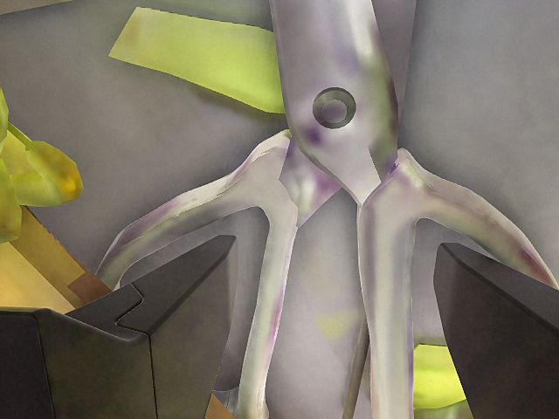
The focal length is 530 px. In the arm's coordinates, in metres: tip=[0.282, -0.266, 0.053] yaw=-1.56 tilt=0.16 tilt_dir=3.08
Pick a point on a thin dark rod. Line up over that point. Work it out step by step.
Thin dark rod: at (349, 413)
Going straight down, the gripper lands at: (334, 244)
Gap right in the image ≈ 0.007 m
Gap up in the image ≈ -0.054 m
Image right, in the arm's axes = (cos(yaw), sin(yaw)) = (cos(-1.56), sin(-1.56)) = (0.011, -1.000)
Image up, in the arm's axes = (-sin(yaw), cos(yaw)) = (1.000, 0.011)
Move = gap right * image right + gap up * image up = 0.007 * (0.011, -1.000) + (-0.054) * (1.000, 0.011) = (-0.054, -0.008) m
Goal = tip + move = (0.282, -0.266) + (-0.054, -0.008) = (0.228, -0.274) m
Distance to move = sqrt((-0.054)^2 + (-0.008)^2) = 0.055 m
Lined up before moving (within 0.02 m)? 0.055 >= 0.02, so no
